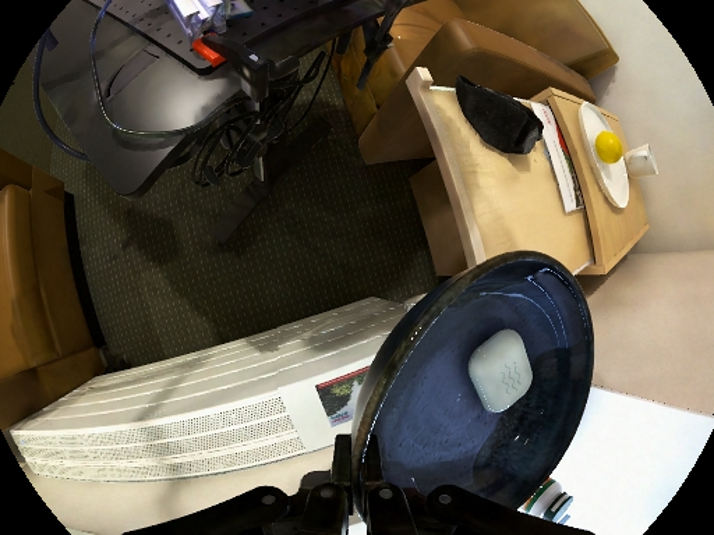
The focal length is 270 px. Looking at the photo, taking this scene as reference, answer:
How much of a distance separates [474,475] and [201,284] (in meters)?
0.940

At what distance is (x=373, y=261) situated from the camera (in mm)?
1011

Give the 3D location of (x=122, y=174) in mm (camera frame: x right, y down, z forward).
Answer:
(-210, -83, 166)

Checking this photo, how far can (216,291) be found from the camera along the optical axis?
0.850 m

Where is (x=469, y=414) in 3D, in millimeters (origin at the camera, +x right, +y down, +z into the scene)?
(80, 105, 161)

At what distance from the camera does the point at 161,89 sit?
175mm

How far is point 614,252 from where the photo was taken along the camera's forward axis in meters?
0.398

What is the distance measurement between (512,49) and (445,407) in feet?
2.215

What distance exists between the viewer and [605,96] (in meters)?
0.526

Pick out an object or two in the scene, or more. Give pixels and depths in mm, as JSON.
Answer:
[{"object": "round white dish", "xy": [619, 187], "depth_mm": 421}, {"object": "yellow fruit", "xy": [605, 145], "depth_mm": 345}, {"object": "black cloth", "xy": [497, 120], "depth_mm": 302}, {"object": "white mug", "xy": [639, 163], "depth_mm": 410}, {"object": "white printed leaflet", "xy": [559, 163], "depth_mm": 377}]

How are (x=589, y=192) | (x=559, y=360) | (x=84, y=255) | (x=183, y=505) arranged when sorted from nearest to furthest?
(x=559, y=360)
(x=183, y=505)
(x=589, y=192)
(x=84, y=255)

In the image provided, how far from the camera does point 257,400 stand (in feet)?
1.046

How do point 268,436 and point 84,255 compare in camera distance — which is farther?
point 84,255

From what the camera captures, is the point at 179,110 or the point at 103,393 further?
the point at 103,393

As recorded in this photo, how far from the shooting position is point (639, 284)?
1.402ft

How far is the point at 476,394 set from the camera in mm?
164

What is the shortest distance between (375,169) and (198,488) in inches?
43.48

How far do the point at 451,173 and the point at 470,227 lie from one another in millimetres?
72
